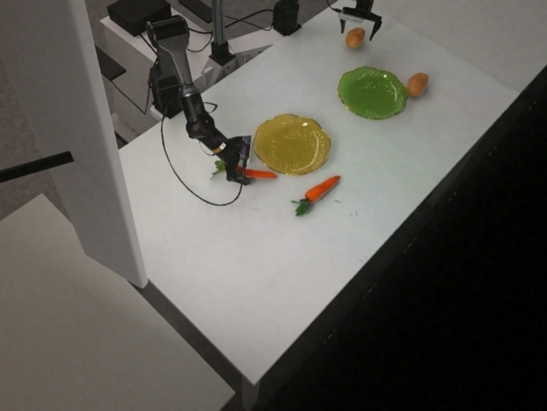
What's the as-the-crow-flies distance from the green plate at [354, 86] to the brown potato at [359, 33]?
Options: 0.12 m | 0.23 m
0.23 m

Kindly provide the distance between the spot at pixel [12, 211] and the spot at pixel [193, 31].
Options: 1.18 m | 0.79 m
1.18 m

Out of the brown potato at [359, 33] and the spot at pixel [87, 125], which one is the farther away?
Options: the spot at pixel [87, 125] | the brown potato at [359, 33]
the brown potato at [359, 33]

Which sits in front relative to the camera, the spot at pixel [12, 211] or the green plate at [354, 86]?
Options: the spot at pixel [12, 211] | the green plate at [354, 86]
the green plate at [354, 86]

